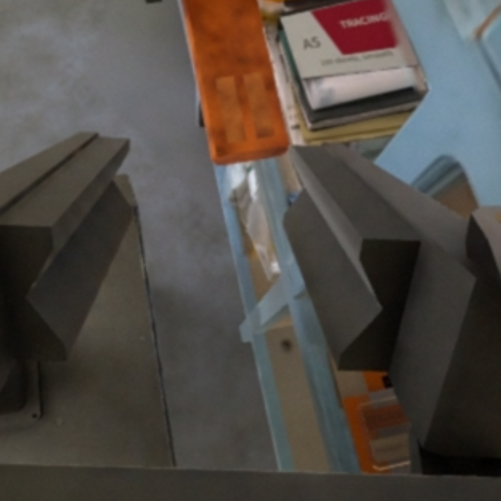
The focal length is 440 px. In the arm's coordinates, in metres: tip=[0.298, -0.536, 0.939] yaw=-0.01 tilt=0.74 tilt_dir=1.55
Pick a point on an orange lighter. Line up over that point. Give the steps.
Orange lighter: pixel (227, 65)
Where the gripper would land: (194, 363)
Gap right in the picture ~ 0.005 m
Gap up in the picture ~ 0.043 m
Picture right, in the arm's axes = (cos(yaw), sin(yaw)) = (cos(-0.01), sin(-0.01)) = (1.000, -0.010)
Picture up, in the arm's axes = (-sin(yaw), cos(yaw)) = (0.010, 1.000)
Move = gap right * picture right + gap up * picture up = 0.005 * (1.000, -0.010) + 0.043 * (0.010, 1.000) = (0.005, 0.043) m
Goal = tip + move = (0.298, -0.536) + (0.005, 0.043) = (0.303, -0.493) m
Distance to move = sqrt(0.005**2 + 0.043**2) = 0.043 m
Lined up already (within 0.02 m)? 0.043 >= 0.02, so no
